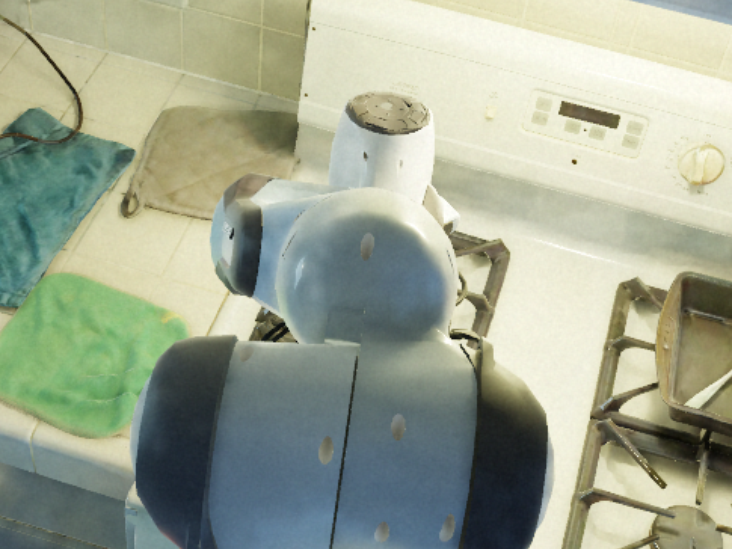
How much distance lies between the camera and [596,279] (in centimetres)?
164.9

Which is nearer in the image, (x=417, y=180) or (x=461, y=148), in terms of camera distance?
(x=417, y=180)

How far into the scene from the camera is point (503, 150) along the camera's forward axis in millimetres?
1577

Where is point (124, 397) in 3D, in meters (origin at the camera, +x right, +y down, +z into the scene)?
(-0.261, 0.133, 1.434)

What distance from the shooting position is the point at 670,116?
1.506 m

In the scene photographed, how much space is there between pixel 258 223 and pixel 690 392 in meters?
0.791

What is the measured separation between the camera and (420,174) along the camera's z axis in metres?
1.057

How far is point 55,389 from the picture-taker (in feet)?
4.739

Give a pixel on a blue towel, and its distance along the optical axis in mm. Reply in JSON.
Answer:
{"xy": [9, 189], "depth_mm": 1635}

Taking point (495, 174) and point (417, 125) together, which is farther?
point (495, 174)

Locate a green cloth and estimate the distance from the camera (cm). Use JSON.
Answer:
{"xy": [79, 350], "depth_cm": 148.5}

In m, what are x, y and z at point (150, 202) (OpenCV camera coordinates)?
(-0.267, -0.089, 1.641)

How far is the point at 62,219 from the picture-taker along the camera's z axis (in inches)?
63.32

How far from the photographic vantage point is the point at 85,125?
1.731 metres

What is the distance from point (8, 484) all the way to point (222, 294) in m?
0.324

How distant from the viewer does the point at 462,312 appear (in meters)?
1.626

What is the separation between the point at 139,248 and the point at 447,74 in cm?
42.4

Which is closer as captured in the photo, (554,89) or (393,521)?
(393,521)

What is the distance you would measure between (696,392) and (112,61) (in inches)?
35.53
